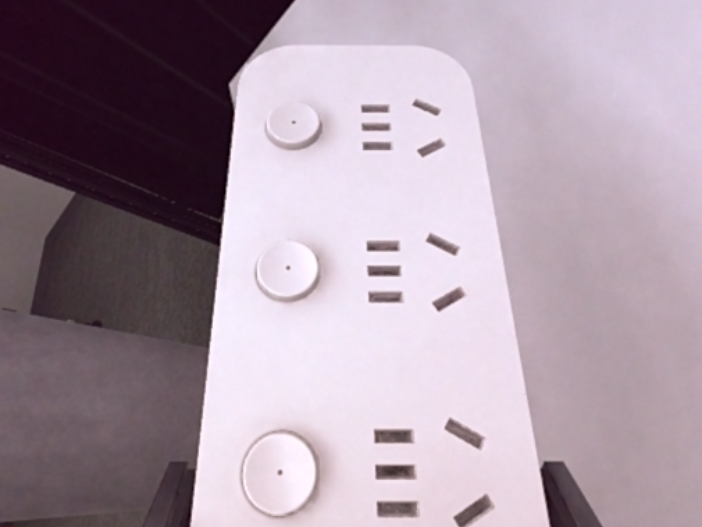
[request] depth from camera for the white power strip at pixel (391, 416)
[reply] It's roughly 4 in from the lens.
[request] distance from camera to the spot at (581, 396)?
[reply] Its depth is about 7 in.
[request] I need to know: is the spot at (213, 410) nearer the camera than the spot at (591, 14) is? Write 1 for yes and 0 for no.
[reply] 1
